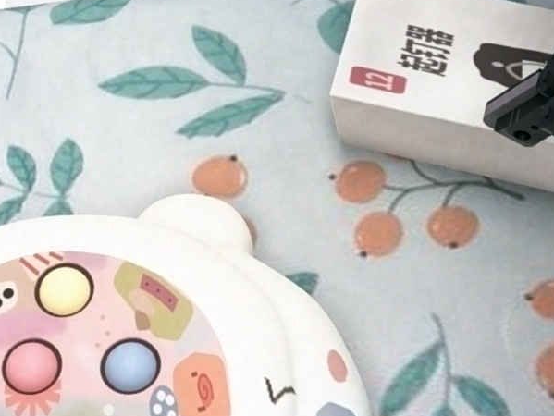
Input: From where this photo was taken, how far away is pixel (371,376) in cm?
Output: 101.5 cm.
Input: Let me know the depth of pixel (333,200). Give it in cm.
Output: 105.2 cm.
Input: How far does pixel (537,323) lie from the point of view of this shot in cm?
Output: 101.9 cm.
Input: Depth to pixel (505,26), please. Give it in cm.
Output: 101.6 cm.
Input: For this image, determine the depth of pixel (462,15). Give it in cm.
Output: 102.1 cm.
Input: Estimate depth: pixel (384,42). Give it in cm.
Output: 101.9 cm.
